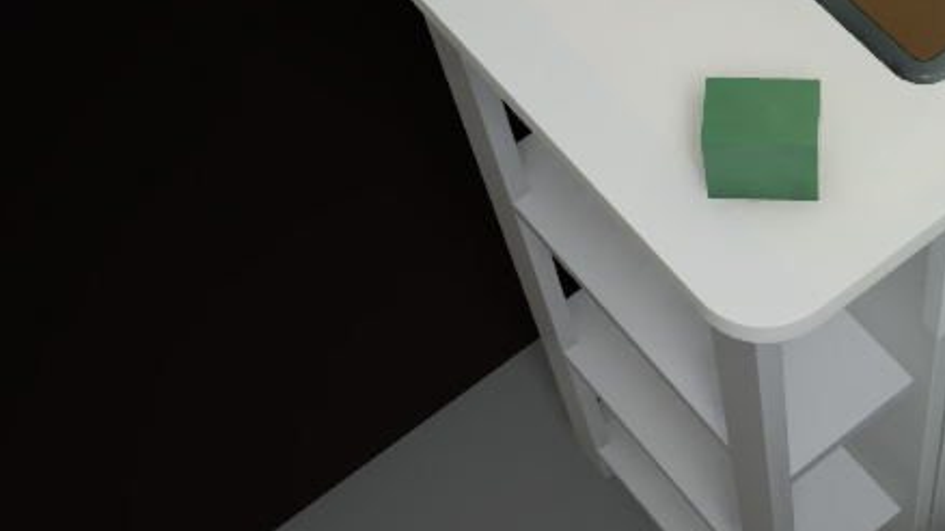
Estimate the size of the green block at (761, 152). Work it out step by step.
Real size: about 4.4 cm
Edge pixels: (761, 77), (761, 200)
Apparent size = 200 - 77 = 123 px
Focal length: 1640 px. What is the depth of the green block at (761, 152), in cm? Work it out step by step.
Distance = focal length * real size / apparent size = 1640 * 4.4 / 123 = 58.7 cm
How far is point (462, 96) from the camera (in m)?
0.74
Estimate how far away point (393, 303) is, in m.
1.19
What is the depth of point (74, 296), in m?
1.22
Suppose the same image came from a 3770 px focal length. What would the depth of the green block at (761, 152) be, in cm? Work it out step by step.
Distance = focal length * real size / apparent size = 3770 * 4.4 / 123 = 134.9 cm
